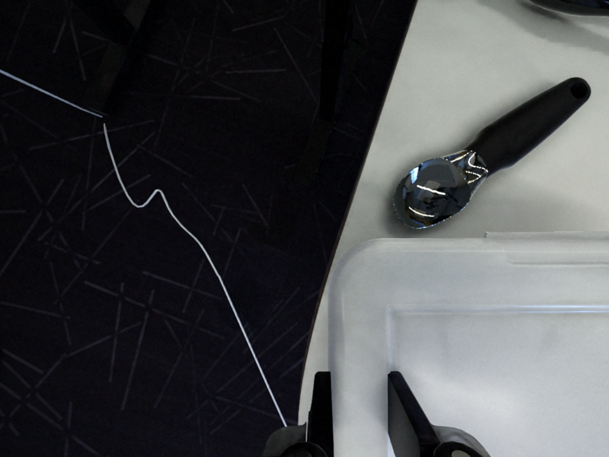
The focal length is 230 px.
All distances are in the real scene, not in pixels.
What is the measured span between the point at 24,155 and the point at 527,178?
1.50m

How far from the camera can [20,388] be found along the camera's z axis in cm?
94.7

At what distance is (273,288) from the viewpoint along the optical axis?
0.92 m

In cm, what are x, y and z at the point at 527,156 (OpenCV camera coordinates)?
(18.7, -6.0, 17.5)

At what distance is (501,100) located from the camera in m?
0.18

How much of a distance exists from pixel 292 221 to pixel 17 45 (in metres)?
1.27

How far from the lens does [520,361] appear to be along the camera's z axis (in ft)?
0.28

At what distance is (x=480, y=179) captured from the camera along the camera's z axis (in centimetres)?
15.5

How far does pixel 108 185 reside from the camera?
98.1cm

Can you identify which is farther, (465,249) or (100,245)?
(100,245)

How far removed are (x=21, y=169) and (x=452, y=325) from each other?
4.798ft

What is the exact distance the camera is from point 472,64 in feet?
0.60

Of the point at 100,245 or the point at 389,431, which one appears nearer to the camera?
the point at 389,431

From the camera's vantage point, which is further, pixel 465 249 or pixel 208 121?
pixel 208 121

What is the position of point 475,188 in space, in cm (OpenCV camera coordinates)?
(12.5, -2.9, 15.6)

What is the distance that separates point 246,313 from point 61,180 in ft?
2.85

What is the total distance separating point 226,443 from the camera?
89.6cm
